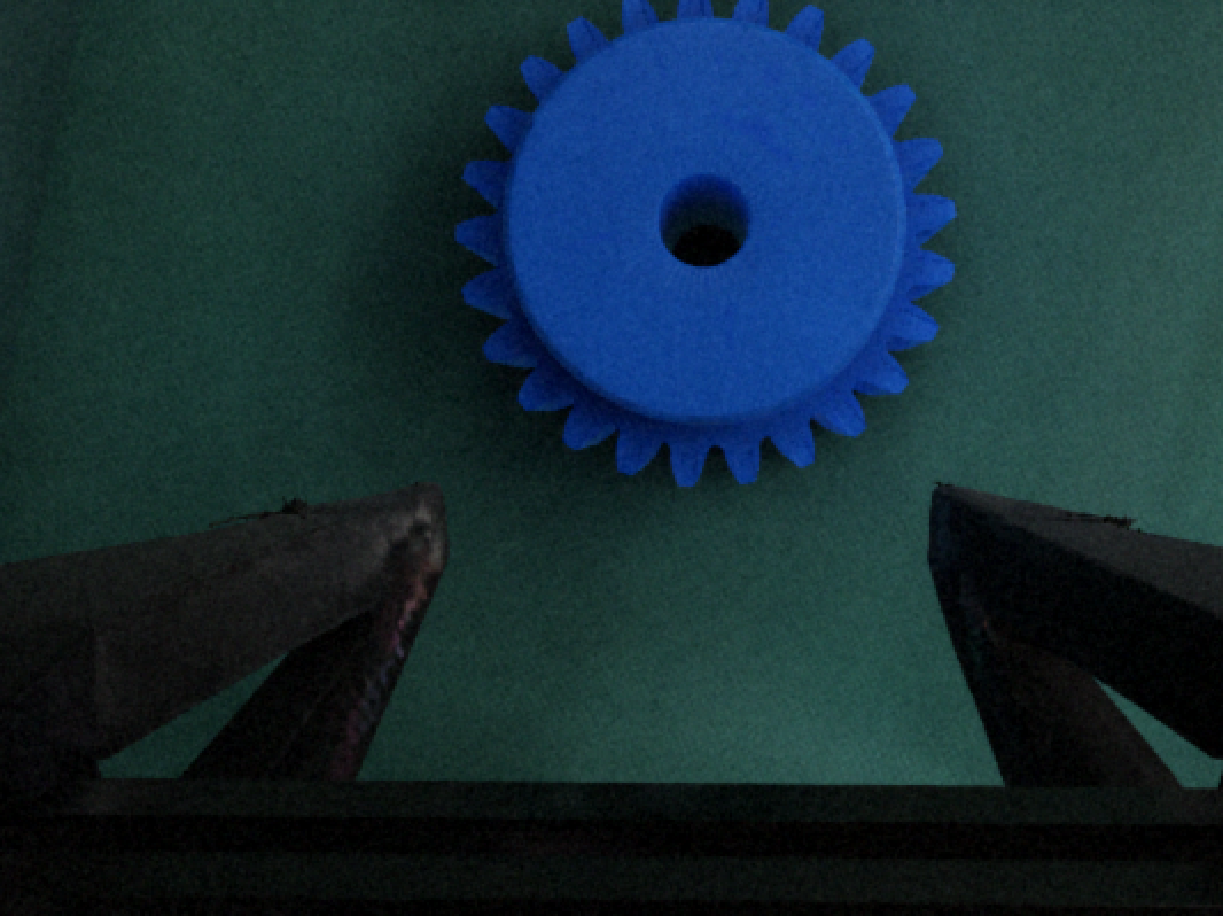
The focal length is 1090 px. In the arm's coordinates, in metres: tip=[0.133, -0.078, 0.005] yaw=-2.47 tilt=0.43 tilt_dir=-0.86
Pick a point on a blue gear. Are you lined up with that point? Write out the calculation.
Blue gear: at (616, 285)
Spot straight below the gripper: (697, 479)
Gap right in the picture ≈ -0.011 m
Gap up in the picture ≈ 0.032 m
Picture right, in the arm's axes = (cos(yaw), sin(yaw)) = (cos(-2.47), sin(-2.47)) = (-0.783, -0.622)
Picture up, in the arm's axes = (-sin(yaw), cos(yaw)) = (0.622, -0.783)
Move = gap right × picture right + gap up × picture up = -0.011 × (-0.783, -0.622) + 0.032 × (0.622, -0.783) = (0.029, -0.018) m
Target = tip + move = (0.133, -0.078) + (0.029, -0.018) = (0.162, -0.096) m
Length of the move = √(0.029² + (-0.018)²) = 0.034 m
Lined up (within 0.02 m)? 0.034 ≥ 0.02, so no
